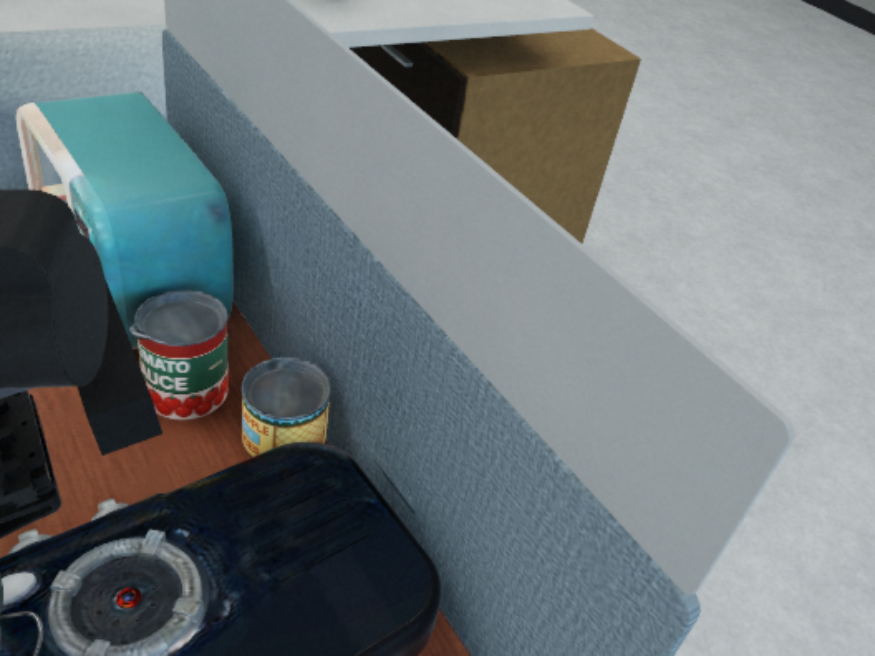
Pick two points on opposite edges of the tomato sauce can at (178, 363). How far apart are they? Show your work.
True size: about 10.3 cm
Endpoints: (177, 290), (180, 420)
Size in pixels = sqrt((180 - 177)^2 + (420 - 290)^2) = 130 px
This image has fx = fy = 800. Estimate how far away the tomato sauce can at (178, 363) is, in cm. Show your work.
Distance = focal length * true size / size in pixels = 800 * 10.3 / 130 = 63.4 cm
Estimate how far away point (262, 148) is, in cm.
62.3
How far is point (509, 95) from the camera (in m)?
1.586
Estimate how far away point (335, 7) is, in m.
1.311
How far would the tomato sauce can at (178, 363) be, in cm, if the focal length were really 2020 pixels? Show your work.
Distance = focal length * true size / size in pixels = 2020 * 10.3 / 130 = 160.0 cm
